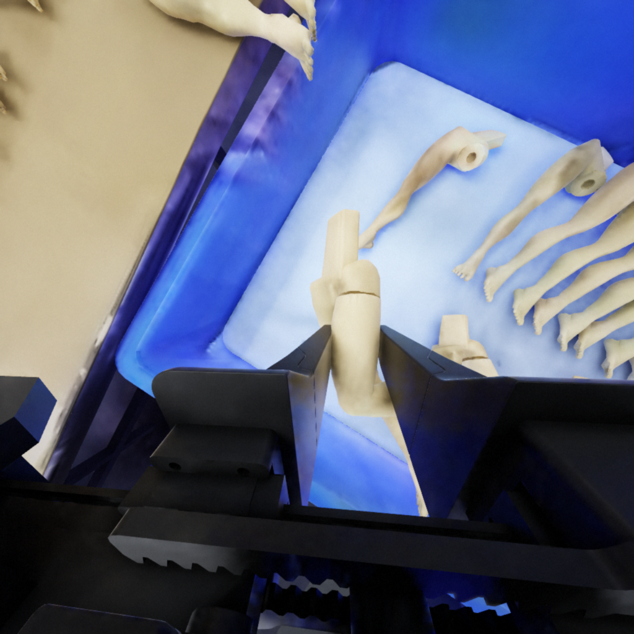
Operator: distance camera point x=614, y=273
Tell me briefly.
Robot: Point x=614, y=273 lies at roughly 191 mm from the camera.
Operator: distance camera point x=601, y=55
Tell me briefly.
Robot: Point x=601, y=55 lies at roughly 172 mm from the camera.
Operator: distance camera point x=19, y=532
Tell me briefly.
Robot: Point x=19, y=532 lies at roughly 37 mm from the camera.
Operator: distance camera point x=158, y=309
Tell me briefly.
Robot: Point x=158, y=309 lies at roughly 163 mm from the camera.
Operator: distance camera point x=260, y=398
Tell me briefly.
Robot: Point x=260, y=398 lies at roughly 39 mm from the camera.
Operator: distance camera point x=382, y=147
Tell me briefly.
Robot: Point x=382, y=147 lies at roughly 240 mm from the camera.
